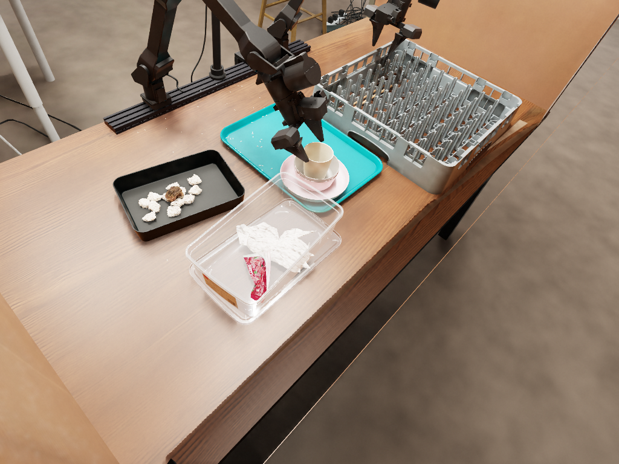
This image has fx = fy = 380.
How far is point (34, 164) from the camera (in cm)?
95.8
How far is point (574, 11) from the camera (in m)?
1.198
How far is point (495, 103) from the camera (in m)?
1.234
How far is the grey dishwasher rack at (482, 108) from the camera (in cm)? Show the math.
Physical size ≈ 50.4 cm
Edge pixels: (350, 62), (481, 150)
Size in pixels = sqrt((481 - 350)^2 + (150 - 62)^2) = 158 px
Distance from the camera = focal length * physical size / size in pixels = 380 * 50.4 / 158 = 121.2 cm
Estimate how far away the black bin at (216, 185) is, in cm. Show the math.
Physical size ≈ 27.2 cm
Edge pixels: (125, 212), (232, 171)
Size in pixels = sqrt((232 - 125)^2 + (212 - 171)^2) = 115 px
Distance from the camera = focal length * physical size / size in pixels = 380 * 27.2 / 115 = 89.9 cm
